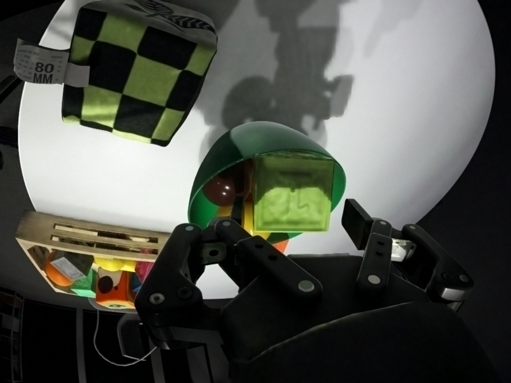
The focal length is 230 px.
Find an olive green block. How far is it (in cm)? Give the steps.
Position in the image: (284, 185)
Edges: (252, 191), (332, 192)
Size in pixels = √((332 - 252)² + (192 - 191)²) = 80 px
Physical size ≈ 5.4 cm
Distance from the camera = focal length × physical size / size in pixels = 230 × 5.4 / 80 = 15.5 cm
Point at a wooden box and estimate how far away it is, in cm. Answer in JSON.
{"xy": [135, 239], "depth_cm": 34.6}
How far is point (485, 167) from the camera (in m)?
0.523
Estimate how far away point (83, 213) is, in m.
0.274
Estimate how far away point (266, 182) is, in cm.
15.0
